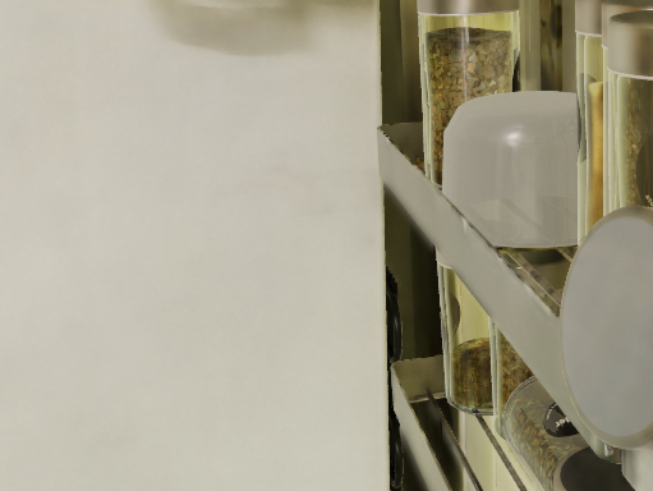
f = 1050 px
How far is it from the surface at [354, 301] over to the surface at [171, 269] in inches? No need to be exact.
5 inches
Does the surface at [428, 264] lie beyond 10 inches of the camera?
Yes
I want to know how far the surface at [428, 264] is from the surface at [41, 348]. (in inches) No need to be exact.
13 inches
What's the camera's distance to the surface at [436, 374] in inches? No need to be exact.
22 inches
